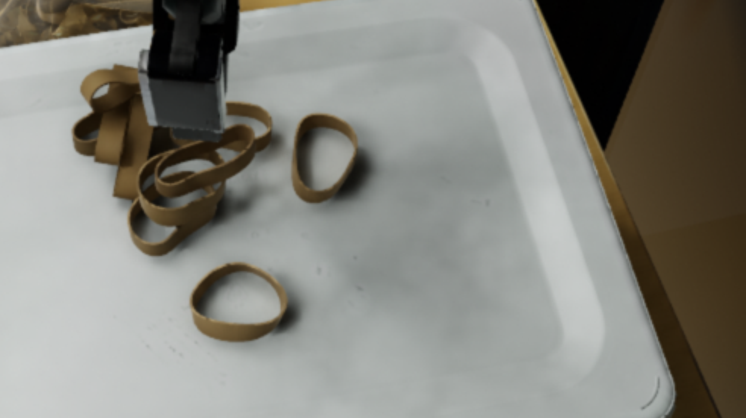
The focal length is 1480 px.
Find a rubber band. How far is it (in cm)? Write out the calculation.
Position in the image: (316, 118)
Edges: (292, 155), (354, 162)
Size in the image = √((354 - 292)² + (162 - 155)²) = 62 px
Real size ≈ 3.2 cm
Depth = focal length × real size / size in the image = 1480 × 3.2 / 62 = 76.4 cm
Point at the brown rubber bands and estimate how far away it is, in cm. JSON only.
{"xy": [166, 220], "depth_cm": 72.2}
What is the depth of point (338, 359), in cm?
70.0
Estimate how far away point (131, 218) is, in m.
0.735
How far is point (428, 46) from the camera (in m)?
0.801
